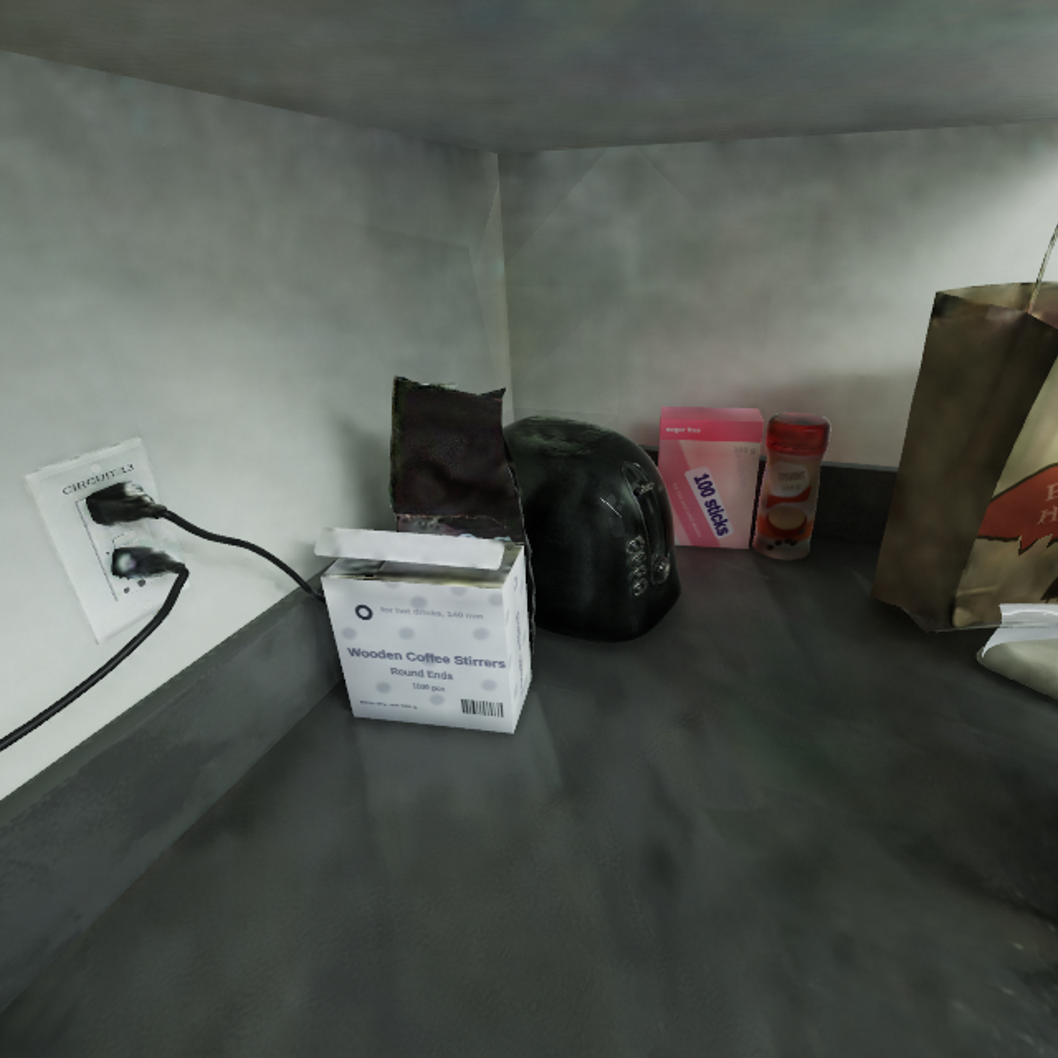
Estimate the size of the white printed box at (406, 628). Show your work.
Actual size ~ 16.0 cm
Endpoints: (330, 623), (528, 638)
Size in pixels = sqrt((528 - 330)**2 + (638 - 623)**2) = 199 px
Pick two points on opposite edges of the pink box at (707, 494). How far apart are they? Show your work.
Actual size ~ 17.7 cm
Endpoints: (705, 546), (712, 407)
Size in pixels = sqrt((712 - 705)**2 + (546 - 407)**2) = 139 px
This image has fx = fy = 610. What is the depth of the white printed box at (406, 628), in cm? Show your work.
Distance from the camera = focal length * actual size / size in pixels = 610 * 16.0 / 199 = 49.0 cm
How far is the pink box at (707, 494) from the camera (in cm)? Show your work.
Distance from the camera = focal length * actual size / size in pixels = 610 * 17.7 / 139 = 77.7 cm
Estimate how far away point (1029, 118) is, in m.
0.567
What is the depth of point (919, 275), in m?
0.678
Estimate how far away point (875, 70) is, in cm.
37.1
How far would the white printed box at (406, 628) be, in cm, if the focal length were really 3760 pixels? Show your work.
Distance from the camera = focal length * actual size / size in pixels = 3760 * 16.0 / 199 = 302.3 cm
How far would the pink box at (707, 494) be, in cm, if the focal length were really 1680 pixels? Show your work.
Distance from the camera = focal length * actual size / size in pixels = 1680 * 17.7 / 139 = 213.9 cm
